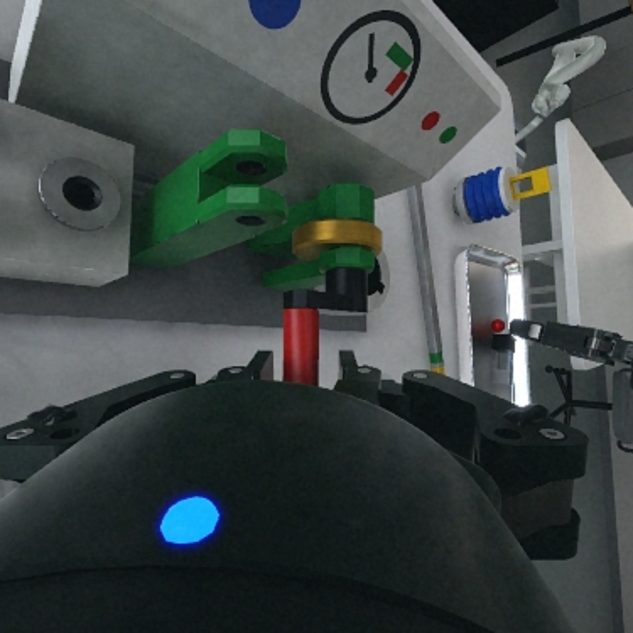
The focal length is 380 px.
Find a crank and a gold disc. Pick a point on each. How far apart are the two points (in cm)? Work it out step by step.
Crank: at (350, 289), depth ≈ 18.7 cm
Gold disc: at (335, 232), depth ≈ 18.2 cm
Offset across the image ≈ 2.8 cm
Depth offset = 18.7 − 18.2 = 0.5 cm
Total distance = √(offset across the image² + depth offset²) = √(2.8² + 0.5²) = 2.8 cm
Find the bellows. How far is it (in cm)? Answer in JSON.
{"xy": [471, 194], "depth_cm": 43.5}
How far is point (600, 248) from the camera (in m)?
1.078
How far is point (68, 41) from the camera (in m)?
0.113
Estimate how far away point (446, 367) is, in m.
0.431
